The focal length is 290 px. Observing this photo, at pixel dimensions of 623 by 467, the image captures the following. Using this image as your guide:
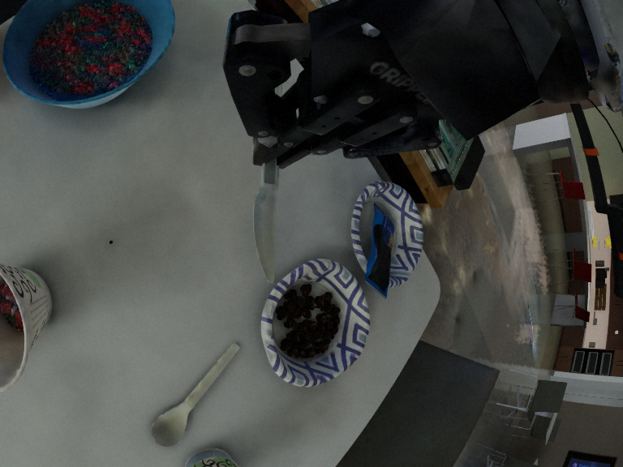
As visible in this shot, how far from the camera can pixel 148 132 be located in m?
0.257

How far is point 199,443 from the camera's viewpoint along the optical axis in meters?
0.257

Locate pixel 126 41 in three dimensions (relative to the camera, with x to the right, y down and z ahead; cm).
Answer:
(-18.9, -19.6, 21.3)

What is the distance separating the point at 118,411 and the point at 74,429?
0.059 m

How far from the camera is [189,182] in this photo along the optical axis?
0.282 meters

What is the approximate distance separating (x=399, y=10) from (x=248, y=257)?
0.282 m

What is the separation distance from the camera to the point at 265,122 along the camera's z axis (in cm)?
12.4

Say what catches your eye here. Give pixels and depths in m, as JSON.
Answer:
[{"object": "plastic knife", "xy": [262, 237], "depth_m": 0.185}, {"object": "paper cup", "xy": [31, 284], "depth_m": 0.146}, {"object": "blue bowl", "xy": [164, 20], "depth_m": 0.216}, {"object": "patterned paper bowl", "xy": [349, 343], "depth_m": 0.354}, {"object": "snack packet", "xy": [381, 261], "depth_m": 0.369}, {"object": "spoon", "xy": [169, 427], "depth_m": 0.238}]

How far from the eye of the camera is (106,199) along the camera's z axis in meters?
0.232

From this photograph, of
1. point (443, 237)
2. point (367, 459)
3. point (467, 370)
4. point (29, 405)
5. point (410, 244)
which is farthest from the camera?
point (443, 237)

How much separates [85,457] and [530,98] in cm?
42.9

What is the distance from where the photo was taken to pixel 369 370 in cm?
40.5

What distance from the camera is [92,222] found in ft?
0.732

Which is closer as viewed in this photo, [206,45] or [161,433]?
[161,433]

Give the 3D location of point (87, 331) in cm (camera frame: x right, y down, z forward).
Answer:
(-21.2, 9.3, 21.1)

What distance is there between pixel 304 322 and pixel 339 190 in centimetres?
17.8

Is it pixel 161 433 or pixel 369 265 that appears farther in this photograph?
pixel 369 265

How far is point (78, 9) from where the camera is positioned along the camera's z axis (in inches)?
6.92
